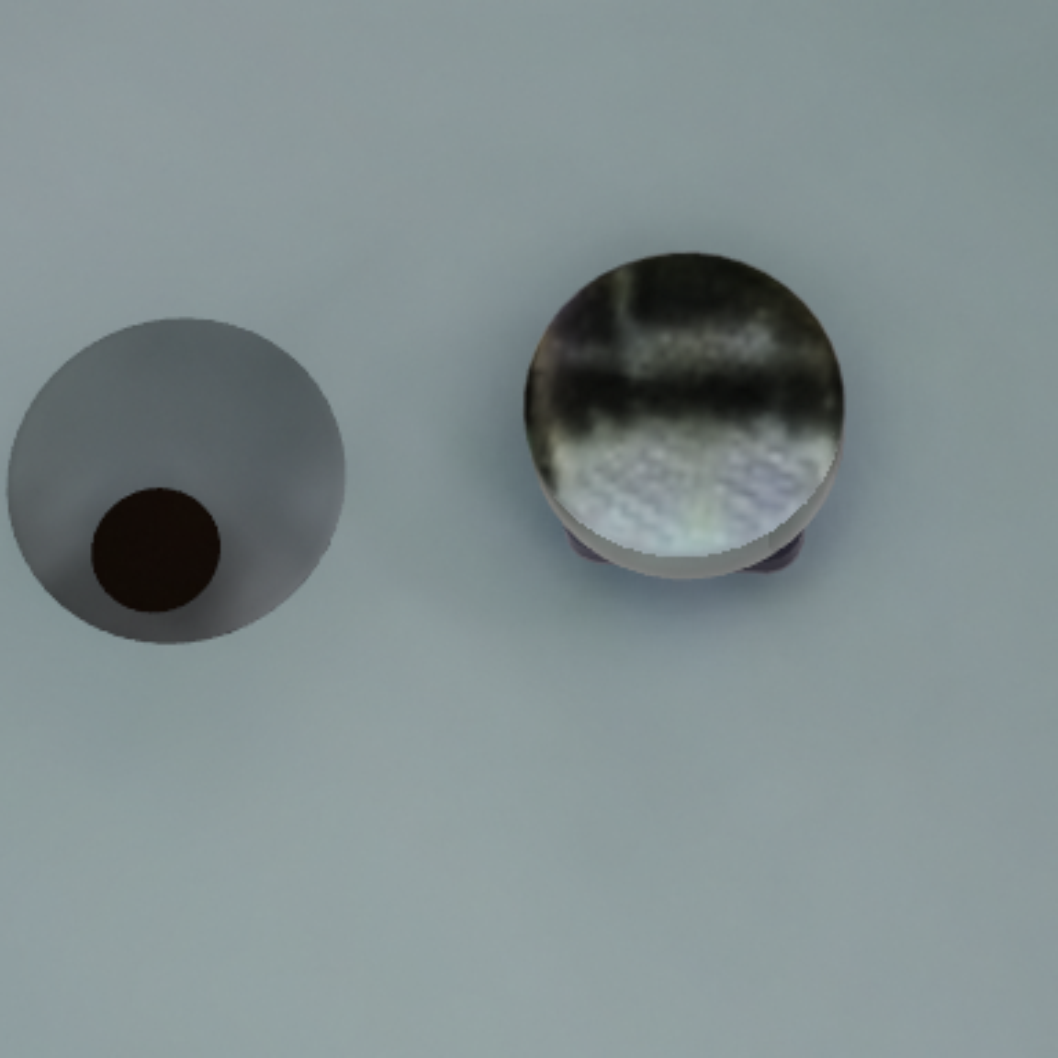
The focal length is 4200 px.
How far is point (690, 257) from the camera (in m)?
0.813
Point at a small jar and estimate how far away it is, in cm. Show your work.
Pixel: (714, 458)
Opposite edges: (684, 251), (684, 577)
Apparent size = 577 - 251 = 326 px
Physical size ≈ 6.4 cm
Depth = focal length * physical size / apparent size = 4200 * 6.4 / 326 = 82.5 cm
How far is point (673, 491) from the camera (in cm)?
79.9
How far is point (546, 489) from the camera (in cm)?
80.5
